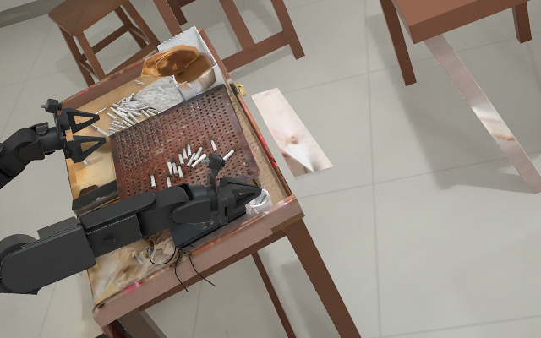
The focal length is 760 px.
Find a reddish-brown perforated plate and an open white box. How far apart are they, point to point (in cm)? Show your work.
Reddish-brown perforated plate: pixel (197, 115), depth: about 189.3 cm
Open white box: pixel (188, 76), depth: about 192.3 cm
Offset in the image plane: about 10.4 cm
Depth offset = 192.3 - 189.3 = 3.0 cm
Total distance = sqrt(offset in the image plane^2 + depth offset^2) = sqrt(10.4^2 + 3.0^2) = 10.8 cm
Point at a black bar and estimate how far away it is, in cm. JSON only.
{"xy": [92, 200], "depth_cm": 185.6}
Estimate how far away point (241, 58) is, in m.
3.334
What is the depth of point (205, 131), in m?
1.830
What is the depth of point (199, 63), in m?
1.940
